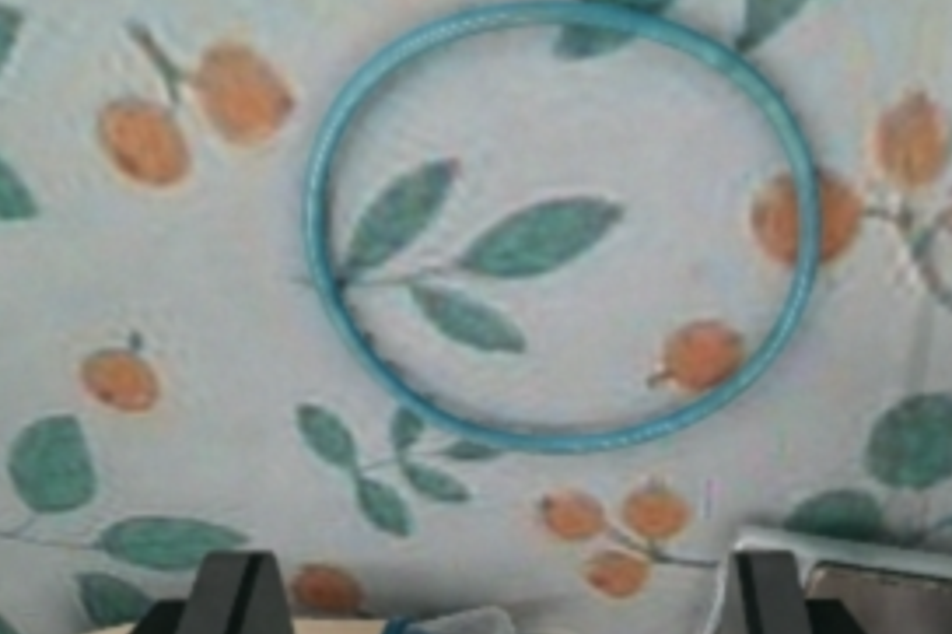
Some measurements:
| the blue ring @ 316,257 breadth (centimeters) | 13.0 |
